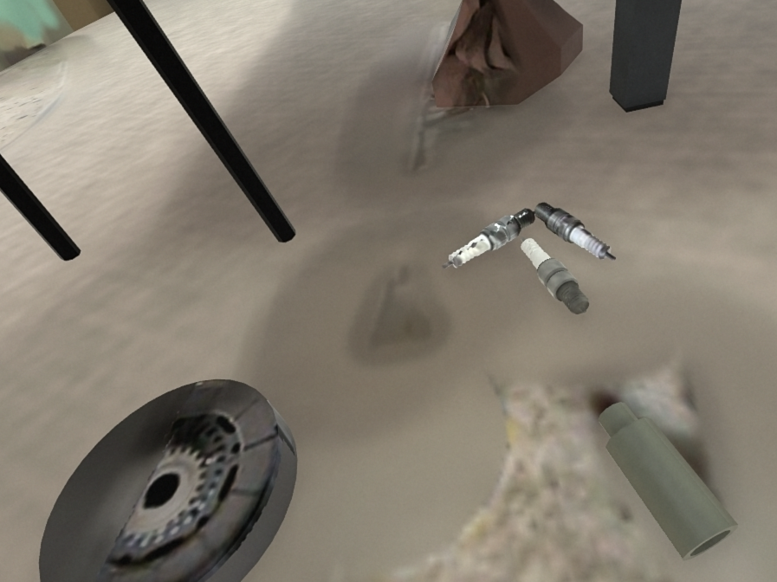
**Estimate, in the real 3D scene, the distance from the spark plug at pixel <569, 231> to the small socket at pixel <642, 442>.**
16.2 cm

**Please work out how wide the small socket at pixel <642, 442> is.**
2.5 cm

**How far is the spark plug at pixel <569, 231> from where the picture was taken?**
32.1 cm

**Need depth of the small socket at pixel <642, 442> from the camera.**
19.6 cm

